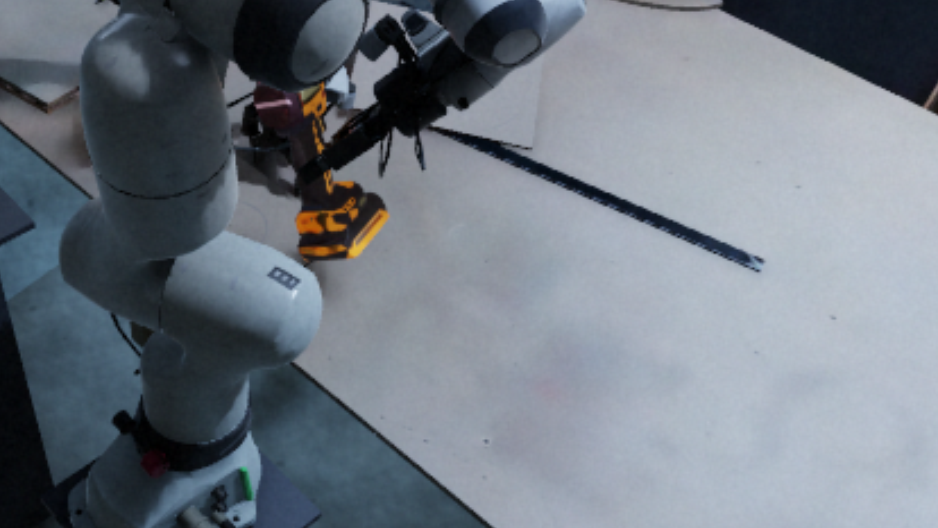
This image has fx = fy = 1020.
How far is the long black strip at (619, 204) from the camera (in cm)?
157.2
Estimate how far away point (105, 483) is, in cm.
108.7
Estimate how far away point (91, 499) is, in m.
1.103
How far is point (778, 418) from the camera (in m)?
1.336
